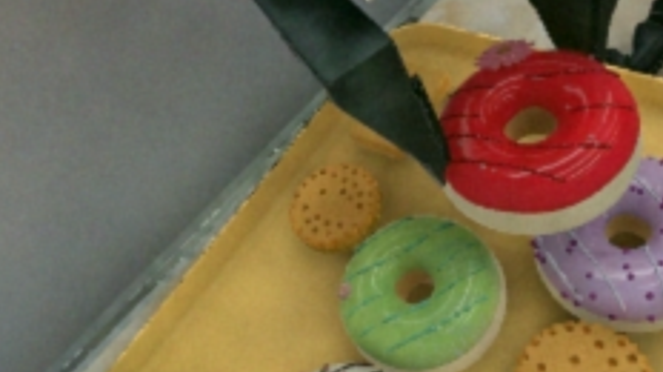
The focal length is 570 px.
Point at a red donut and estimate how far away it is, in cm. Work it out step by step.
Location: (527, 78)
Opposite edges: (541, 52), (541, 234)
Size in pixels = 234 - 52 = 182 px
True size ~ 6.3 cm
Distance = focal length * true size / size in pixels = 570 * 6.3 / 182 = 19.7 cm
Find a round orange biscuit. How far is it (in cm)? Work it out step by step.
Location: (318, 216)
Opposite edges: (303, 241), (371, 173)
Size in pixels = sqrt((371 - 303)**2 + (241 - 173)**2) = 96 px
True size ~ 4.8 cm
Distance = focal length * true size / size in pixels = 570 * 4.8 / 96 = 28.5 cm
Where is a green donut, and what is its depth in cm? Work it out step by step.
Location: (464, 299)
Opposite edges: (354, 344), (491, 252)
Size in pixels = sqrt((491 - 354)**2 + (344 - 252)**2) = 165 px
True size ~ 6.5 cm
Distance = focal length * true size / size in pixels = 570 * 6.5 / 165 = 22.5 cm
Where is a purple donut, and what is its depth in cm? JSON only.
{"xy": [610, 293], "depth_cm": 20.0}
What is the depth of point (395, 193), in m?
0.287
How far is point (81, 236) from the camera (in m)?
0.355
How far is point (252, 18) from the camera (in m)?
0.357
